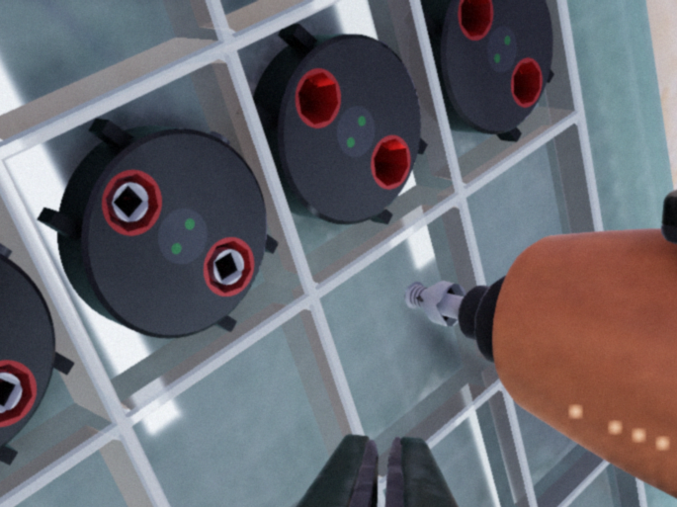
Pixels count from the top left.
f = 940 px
Prompt: If the gripper were to line up with the dark grey disc at column 340, row 161, would it shift left or right?
Response: Left

Prompt: How close are the fingertips to point column 120, row 182, distance-wise? Roughly is fine.
Response: 8 centimetres

Prompt: Where is point column 286, row 35 left-right relative to the gripper fingers, and how far? Roughly is fine.
Response: Left by 2 centimetres

Prompt: How far is it from the fingertips to point column 647, row 46? Roughly is fine.
Response: 23 centimetres

